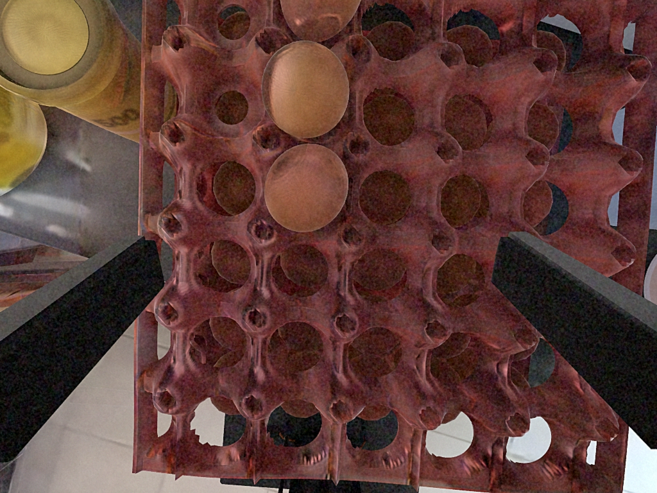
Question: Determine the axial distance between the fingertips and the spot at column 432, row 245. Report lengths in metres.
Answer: ~0.094 metres.

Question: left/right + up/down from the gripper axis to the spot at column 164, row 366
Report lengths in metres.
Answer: Left 0.095 metres and down 0.107 metres.

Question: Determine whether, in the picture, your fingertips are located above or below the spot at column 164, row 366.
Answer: Above.

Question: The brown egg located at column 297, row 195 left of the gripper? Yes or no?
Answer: Yes.

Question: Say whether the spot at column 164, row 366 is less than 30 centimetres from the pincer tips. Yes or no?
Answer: Yes.

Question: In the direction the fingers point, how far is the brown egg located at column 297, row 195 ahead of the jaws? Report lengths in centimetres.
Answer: ~7.6 centimetres.

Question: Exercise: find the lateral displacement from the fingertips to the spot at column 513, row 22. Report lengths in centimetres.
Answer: Right 10.8 centimetres.

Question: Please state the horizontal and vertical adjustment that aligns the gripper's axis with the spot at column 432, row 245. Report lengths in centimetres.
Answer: Right 5.9 centimetres and down 3.6 centimetres.

